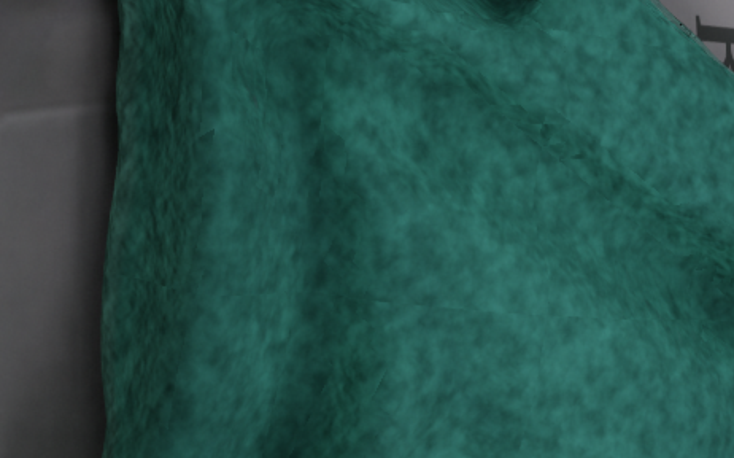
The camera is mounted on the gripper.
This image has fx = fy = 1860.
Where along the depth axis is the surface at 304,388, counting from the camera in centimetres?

27.2 centimeters

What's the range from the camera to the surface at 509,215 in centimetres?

27.8 centimeters

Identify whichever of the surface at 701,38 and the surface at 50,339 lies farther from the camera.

The surface at 701,38

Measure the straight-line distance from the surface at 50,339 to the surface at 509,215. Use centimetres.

7.0 centimeters

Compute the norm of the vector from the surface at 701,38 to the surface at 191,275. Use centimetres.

11.3 centimeters

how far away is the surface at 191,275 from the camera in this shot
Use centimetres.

24.6 centimeters

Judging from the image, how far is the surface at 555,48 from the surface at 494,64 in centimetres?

1.2 centimeters

